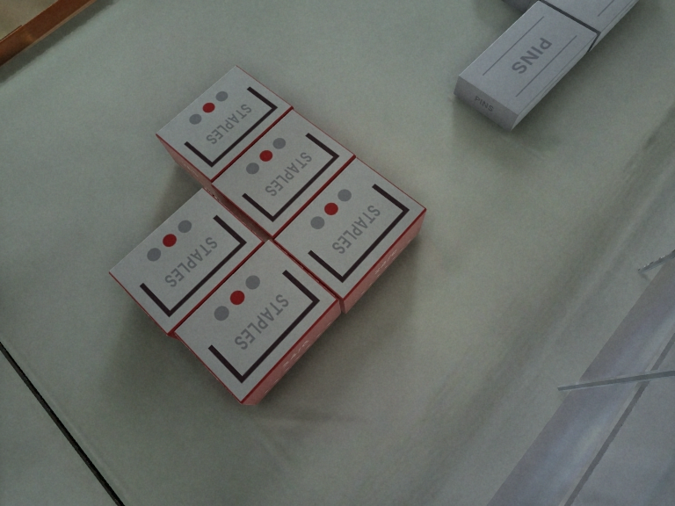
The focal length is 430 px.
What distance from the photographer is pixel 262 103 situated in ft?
0.669

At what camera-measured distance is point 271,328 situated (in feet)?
0.547

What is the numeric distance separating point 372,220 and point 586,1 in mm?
176

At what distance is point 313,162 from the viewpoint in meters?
0.191

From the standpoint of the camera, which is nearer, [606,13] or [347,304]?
[347,304]

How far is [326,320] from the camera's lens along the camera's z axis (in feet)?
0.578

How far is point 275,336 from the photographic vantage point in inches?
6.52

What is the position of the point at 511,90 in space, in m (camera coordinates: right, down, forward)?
(0.085, -0.080, 0.212)

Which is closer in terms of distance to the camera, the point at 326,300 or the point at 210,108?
the point at 326,300

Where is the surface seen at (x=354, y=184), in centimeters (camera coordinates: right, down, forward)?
(0.7, -2.9, 18.7)

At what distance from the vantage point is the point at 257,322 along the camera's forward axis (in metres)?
0.168

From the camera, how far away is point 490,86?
0.214 meters

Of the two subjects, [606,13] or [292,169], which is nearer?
[292,169]

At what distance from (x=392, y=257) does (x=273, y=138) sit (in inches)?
3.01

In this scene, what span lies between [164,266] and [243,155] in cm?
6.0

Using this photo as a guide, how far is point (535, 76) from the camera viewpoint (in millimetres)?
215

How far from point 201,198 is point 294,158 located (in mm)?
44
